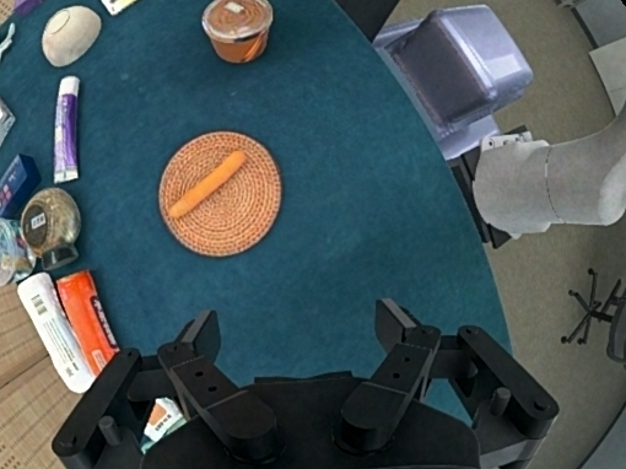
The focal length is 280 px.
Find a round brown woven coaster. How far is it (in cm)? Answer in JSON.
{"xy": [216, 219], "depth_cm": 34.9}
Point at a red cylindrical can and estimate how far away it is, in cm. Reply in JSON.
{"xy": [95, 335], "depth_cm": 30.5}
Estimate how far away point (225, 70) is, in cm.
33.1
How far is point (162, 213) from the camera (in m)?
0.339
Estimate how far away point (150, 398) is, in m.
0.092
